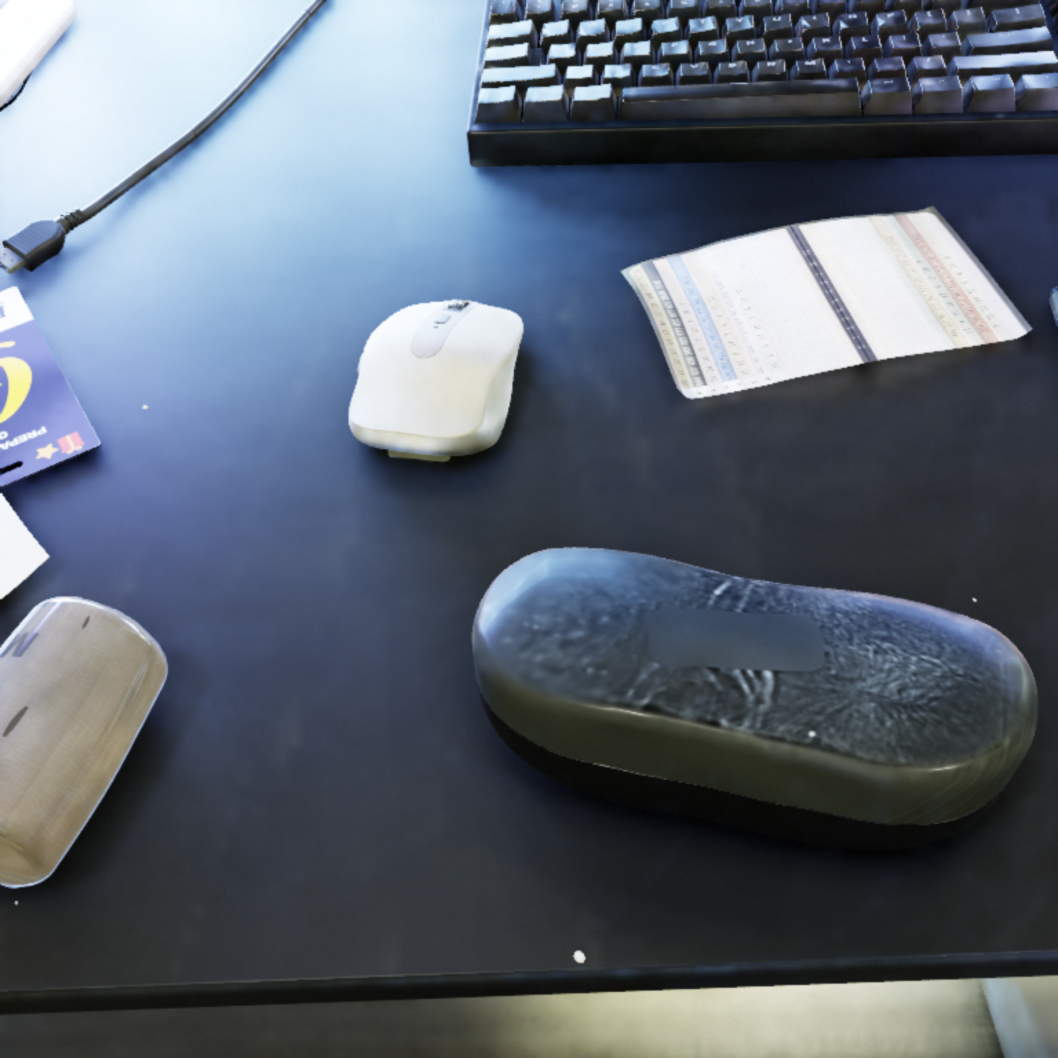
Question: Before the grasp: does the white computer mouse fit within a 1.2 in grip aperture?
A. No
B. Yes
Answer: A

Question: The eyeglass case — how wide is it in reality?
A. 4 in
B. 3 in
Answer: B

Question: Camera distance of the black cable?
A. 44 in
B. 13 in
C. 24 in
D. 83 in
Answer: C

